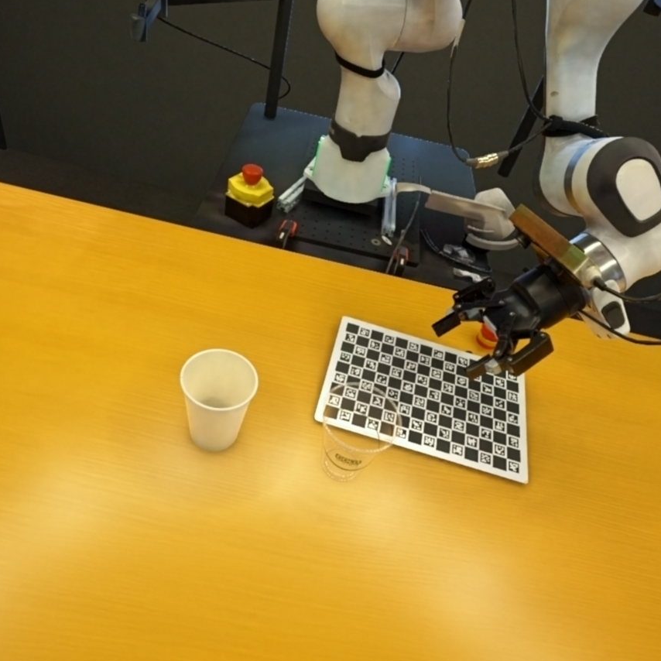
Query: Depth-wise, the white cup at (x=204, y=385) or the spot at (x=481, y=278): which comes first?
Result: the white cup at (x=204, y=385)
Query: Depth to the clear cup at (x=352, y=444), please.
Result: 72.7 centimeters
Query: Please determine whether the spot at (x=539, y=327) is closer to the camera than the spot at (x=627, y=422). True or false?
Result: true
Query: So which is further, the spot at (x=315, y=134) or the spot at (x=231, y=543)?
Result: the spot at (x=315, y=134)
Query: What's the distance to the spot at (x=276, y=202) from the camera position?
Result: 115.7 centimeters
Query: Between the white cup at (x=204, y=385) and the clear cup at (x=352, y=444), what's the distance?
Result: 20.7 centimeters
